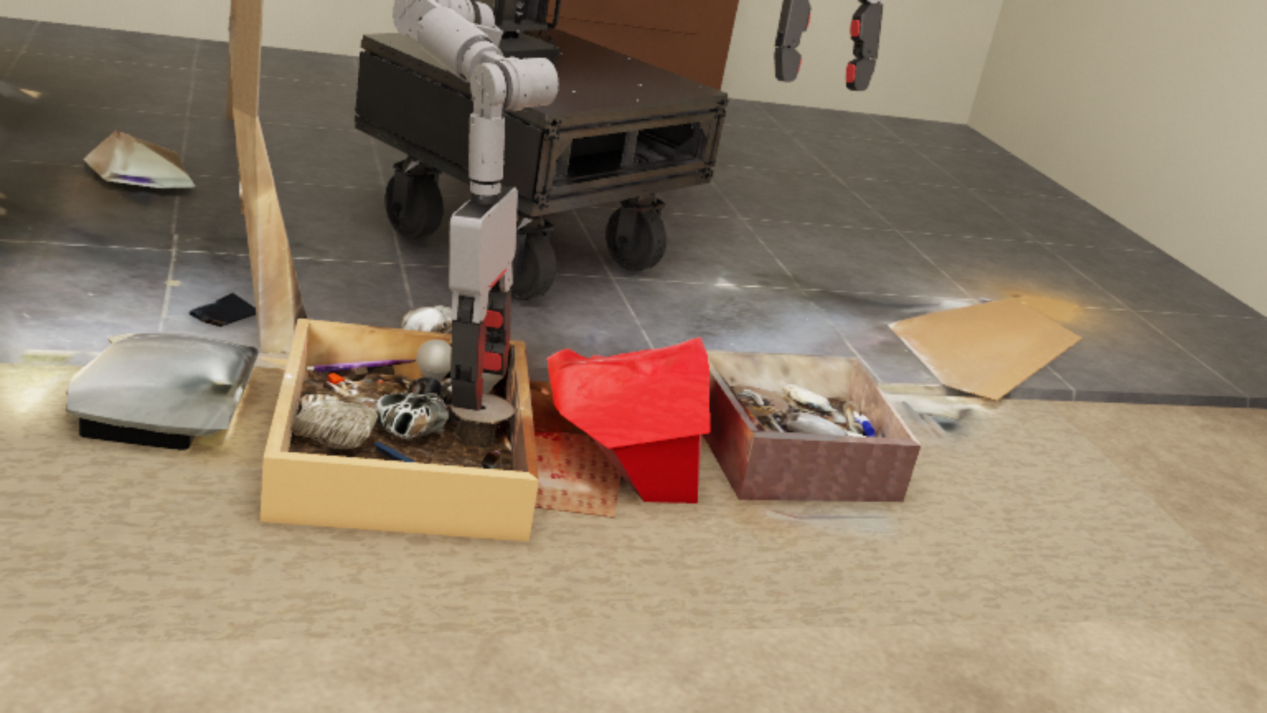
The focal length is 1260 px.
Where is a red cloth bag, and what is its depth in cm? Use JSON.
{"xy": [617, 400], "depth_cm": 188.1}
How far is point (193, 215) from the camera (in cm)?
251.4
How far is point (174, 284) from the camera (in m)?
2.22
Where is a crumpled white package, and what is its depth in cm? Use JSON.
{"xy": [164, 164], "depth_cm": 266.9}
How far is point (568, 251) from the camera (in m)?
2.69
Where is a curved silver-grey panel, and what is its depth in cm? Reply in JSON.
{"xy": [197, 385], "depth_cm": 180.7}
